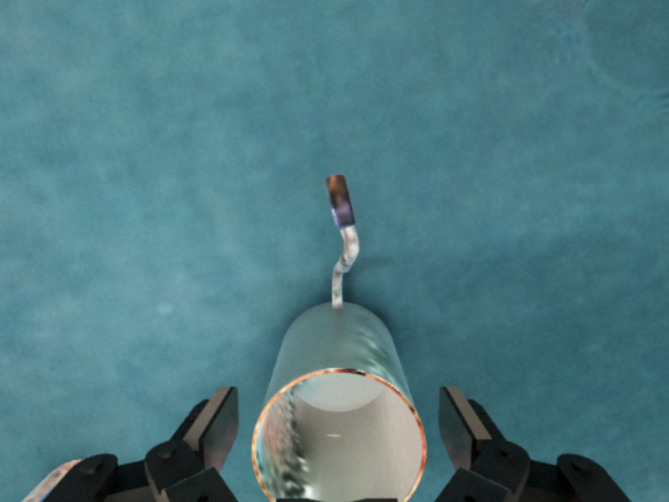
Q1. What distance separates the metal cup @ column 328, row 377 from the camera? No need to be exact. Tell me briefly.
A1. Somewhere near 21 centimetres.

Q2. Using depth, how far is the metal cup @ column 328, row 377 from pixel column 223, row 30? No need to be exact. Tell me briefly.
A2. Somewhere around 20 centimetres.

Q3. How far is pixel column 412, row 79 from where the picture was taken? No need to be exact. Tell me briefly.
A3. I'd say 19 centimetres.

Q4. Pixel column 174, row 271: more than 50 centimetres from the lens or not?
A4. no

